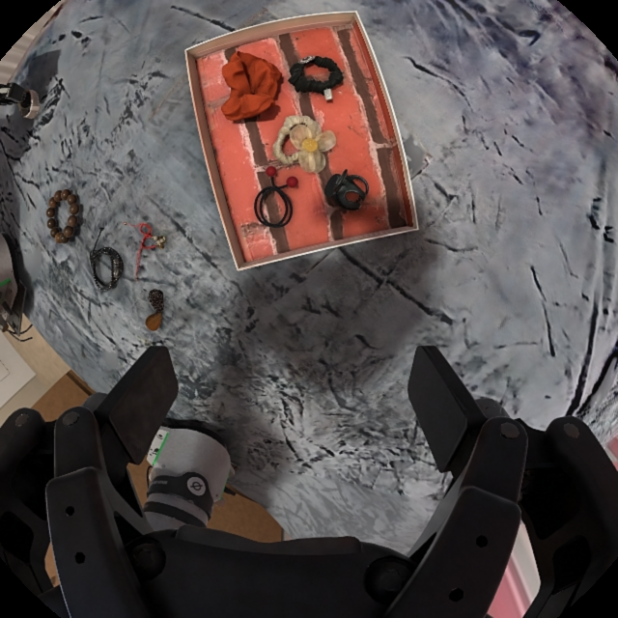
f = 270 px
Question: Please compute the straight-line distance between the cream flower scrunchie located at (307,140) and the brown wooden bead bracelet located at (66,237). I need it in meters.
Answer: Approximately 0.415 meters

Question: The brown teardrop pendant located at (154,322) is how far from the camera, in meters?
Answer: Approximately 0.390 meters

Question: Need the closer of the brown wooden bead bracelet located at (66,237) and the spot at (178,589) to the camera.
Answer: The spot at (178,589)

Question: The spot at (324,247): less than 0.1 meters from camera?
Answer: No

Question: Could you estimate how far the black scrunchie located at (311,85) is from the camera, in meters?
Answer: Approximately 0.265 meters

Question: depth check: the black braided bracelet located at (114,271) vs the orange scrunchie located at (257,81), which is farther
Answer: The black braided bracelet

